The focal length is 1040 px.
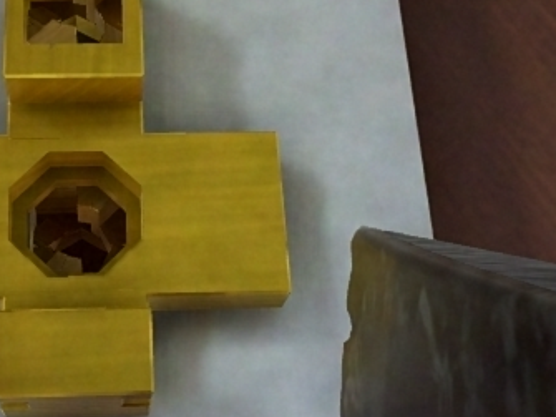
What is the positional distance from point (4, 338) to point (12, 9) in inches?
1.53

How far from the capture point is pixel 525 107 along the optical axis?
6.38 inches

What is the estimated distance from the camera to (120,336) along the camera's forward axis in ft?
0.34

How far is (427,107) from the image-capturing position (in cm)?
16.0

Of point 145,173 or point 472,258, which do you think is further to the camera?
point 145,173

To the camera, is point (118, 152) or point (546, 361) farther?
point (118, 152)

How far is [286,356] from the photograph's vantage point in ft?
0.40

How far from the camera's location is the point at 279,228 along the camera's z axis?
0.12 metres

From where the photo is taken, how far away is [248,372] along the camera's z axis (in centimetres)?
11.9

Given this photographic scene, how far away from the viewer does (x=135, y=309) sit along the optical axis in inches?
4.19

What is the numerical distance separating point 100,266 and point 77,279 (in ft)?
0.07

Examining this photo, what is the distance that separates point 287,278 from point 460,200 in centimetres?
4.6

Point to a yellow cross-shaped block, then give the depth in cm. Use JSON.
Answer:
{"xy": [234, 211], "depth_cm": 11.9}

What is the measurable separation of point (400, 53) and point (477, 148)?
0.03m

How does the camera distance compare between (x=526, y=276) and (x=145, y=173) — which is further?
(x=145, y=173)

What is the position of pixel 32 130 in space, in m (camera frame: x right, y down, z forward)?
(-0.029, -0.009, 0.119)

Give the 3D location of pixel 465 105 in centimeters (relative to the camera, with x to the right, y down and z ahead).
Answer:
(2.8, -1.6, 16.1)

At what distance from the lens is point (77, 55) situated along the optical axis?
0.12m
